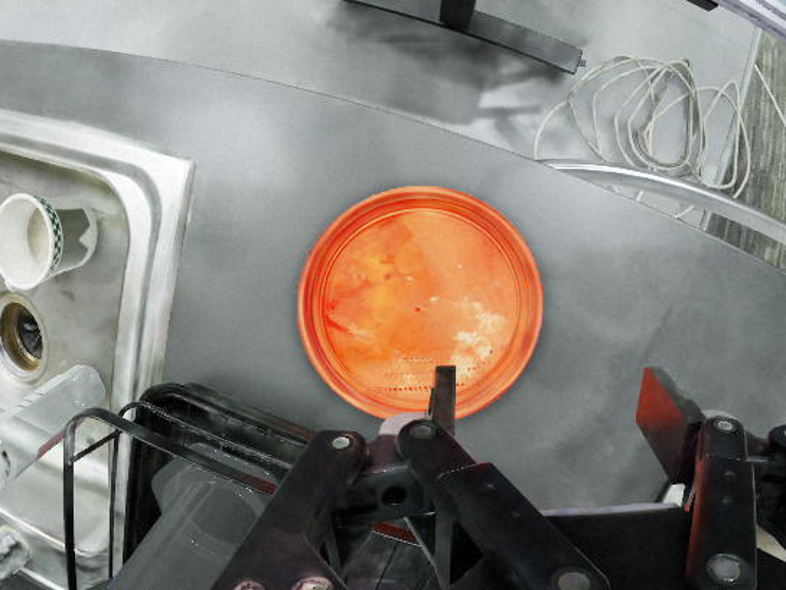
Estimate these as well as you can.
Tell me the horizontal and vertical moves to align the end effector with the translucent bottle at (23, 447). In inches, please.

left 15.3 / down 5.0

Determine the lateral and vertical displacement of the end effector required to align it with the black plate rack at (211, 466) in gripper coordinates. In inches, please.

left 5.9 / down 2.5

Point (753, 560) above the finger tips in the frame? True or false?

False.

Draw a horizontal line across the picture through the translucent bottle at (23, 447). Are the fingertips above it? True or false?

True.

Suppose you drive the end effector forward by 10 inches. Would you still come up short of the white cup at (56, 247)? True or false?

False.

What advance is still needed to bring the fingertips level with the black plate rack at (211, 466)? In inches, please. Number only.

1.3

